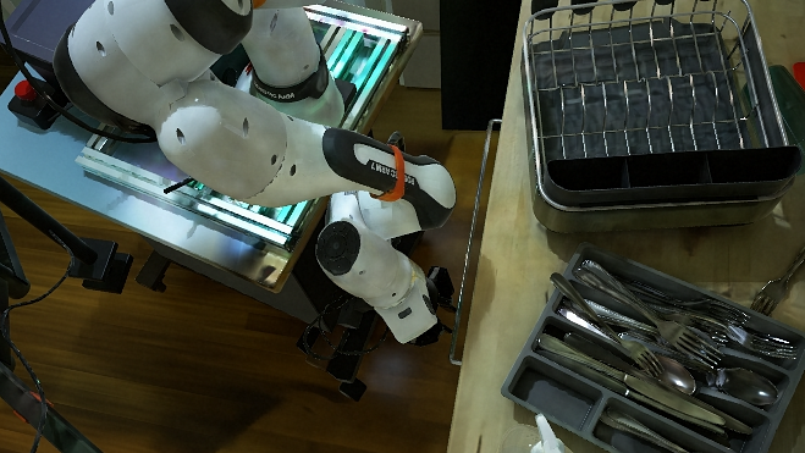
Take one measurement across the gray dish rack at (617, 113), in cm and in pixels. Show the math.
Physical span ≈ 33.5 cm
Endpoints: (525, 118), (777, 107)
Apparent span = √((777 − 525)² + (118 − 107)²) = 252 px
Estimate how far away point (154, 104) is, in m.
0.634
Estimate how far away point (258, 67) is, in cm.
101.9
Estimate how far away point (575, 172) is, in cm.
88.0
